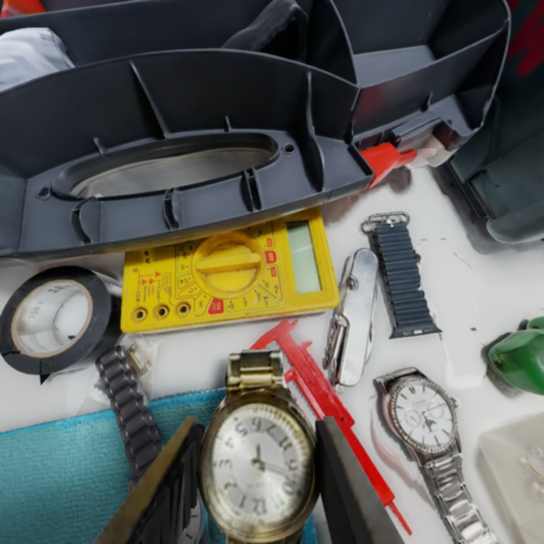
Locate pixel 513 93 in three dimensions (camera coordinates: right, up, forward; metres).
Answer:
(0.134, 0.099, 0.115)

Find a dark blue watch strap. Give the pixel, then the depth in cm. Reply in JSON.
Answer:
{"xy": [401, 286], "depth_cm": 13.9}

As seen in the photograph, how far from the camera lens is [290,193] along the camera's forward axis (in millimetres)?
111

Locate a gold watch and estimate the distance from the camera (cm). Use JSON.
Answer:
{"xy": [280, 467], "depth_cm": 6.6}

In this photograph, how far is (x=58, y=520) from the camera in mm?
104

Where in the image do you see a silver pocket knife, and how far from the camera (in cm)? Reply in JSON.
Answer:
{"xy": [358, 273], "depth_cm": 13.6}

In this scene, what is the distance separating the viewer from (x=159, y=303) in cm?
11.7

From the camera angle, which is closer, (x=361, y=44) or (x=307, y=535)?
(x=307, y=535)

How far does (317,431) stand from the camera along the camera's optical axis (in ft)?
0.23

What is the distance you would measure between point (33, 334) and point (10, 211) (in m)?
0.07

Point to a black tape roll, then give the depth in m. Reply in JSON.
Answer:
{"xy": [29, 348], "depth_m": 0.114}

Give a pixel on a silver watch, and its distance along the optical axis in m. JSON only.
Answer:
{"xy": [438, 441], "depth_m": 0.109}

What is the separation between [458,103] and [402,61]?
47 millimetres

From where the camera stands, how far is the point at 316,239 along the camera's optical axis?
129 mm

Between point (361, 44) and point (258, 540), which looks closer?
point (258, 540)

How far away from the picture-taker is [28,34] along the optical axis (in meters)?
0.09

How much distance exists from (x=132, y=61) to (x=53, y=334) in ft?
0.53

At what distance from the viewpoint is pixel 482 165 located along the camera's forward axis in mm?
138

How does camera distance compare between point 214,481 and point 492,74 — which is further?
point 492,74

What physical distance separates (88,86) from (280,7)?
0.10 metres

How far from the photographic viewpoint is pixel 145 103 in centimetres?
10.4

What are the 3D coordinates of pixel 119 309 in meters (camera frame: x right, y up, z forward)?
(-0.094, -0.023, 0.128)
